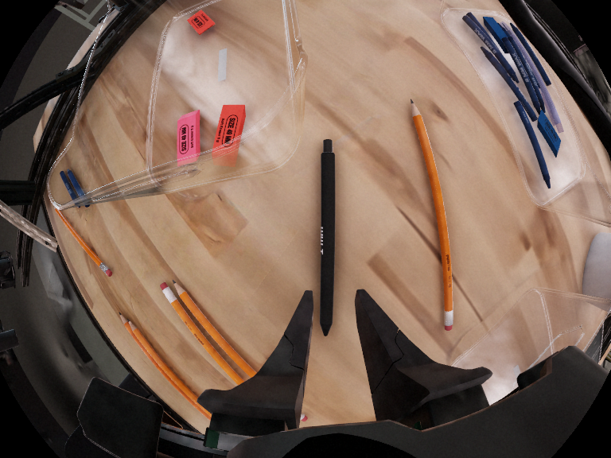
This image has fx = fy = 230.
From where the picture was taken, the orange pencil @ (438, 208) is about 149 mm away.
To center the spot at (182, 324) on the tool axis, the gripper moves 134 mm left and 79 mm down.
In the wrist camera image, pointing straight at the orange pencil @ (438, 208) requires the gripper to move up.
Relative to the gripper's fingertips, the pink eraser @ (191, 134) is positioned 108 mm left, 79 mm up and 90 mm forward.
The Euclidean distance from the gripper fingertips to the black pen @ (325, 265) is 37 mm.
